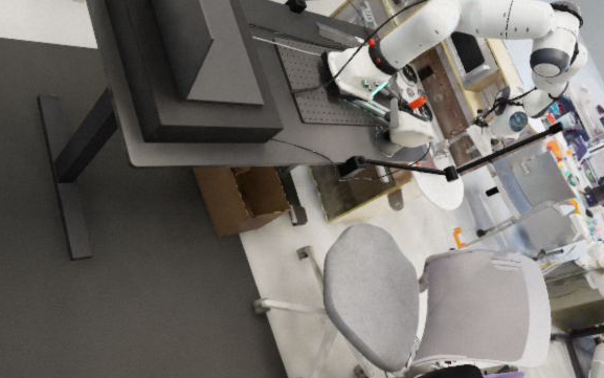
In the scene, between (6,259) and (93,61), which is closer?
(6,259)

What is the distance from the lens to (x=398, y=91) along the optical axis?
79.97 inches

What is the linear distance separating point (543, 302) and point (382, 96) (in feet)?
3.00

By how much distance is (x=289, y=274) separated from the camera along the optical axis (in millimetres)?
2209

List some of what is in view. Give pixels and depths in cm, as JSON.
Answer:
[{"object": "chair", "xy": [513, 308], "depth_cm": 170.4}, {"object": "laptop", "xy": [202, 26], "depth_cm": 98.9}]

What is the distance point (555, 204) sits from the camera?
270.9 centimetres

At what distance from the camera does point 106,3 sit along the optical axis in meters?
1.23

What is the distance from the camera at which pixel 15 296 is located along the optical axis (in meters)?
1.47

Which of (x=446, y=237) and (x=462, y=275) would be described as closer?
(x=462, y=275)

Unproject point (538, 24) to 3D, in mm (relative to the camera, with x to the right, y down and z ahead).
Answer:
(636, -442, 1386)

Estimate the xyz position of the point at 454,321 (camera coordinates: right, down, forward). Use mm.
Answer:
(531, 462, 1745)

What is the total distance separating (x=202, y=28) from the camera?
0.99 metres

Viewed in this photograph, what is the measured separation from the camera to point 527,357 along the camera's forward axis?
5.100 ft

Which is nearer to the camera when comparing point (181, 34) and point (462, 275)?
point (181, 34)

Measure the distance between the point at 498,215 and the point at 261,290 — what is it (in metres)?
2.41

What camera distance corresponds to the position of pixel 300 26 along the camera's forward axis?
69.31 inches

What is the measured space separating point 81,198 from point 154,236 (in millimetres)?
285

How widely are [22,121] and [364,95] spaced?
45.48 inches
